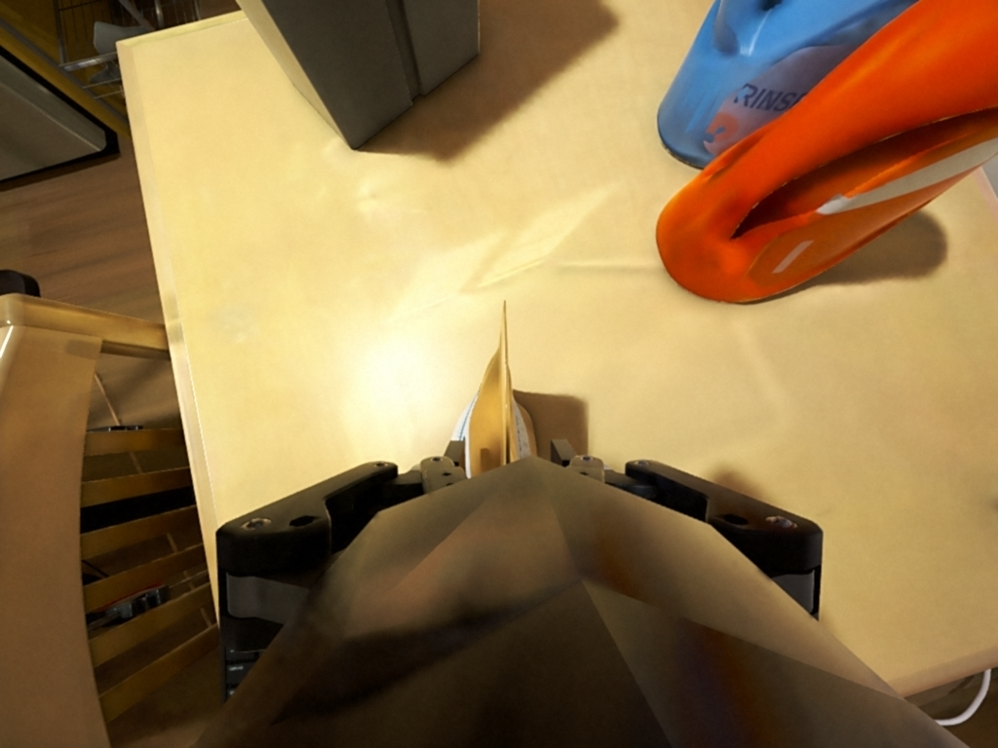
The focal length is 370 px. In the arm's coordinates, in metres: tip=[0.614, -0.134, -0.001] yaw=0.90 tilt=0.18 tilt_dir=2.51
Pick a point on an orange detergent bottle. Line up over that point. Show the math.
Orange detergent bottle: at (808, 206)
Going straight down, the gripper lands at: (508, 460)
Gap right in the picture ≈ 0.220 m
Gap up in the picture ≈ 0.176 m
Picture right, in the arm's axes = (cos(yaw), sin(yaw)) = (cos(0.90), sin(0.90)) = (0.622, 0.783)
Picture up, in the arm's axes = (-sin(yaw), cos(yaw)) = (-0.783, 0.622)
Move = gap right · picture right + gap up · picture up = 0.220 · (0.622, 0.783) + 0.176 · (-0.783, 0.622) = (-0.001, 0.282) m
Target = tip + move = (0.614, -0.134) + (-0.001, 0.282) = (0.613, 0.148) m
Length of the move = √((-0.001)² + 0.282²) = 0.282 m
Lined up to begin with (within 0.02 m)? 0.282 ≥ 0.02, so no
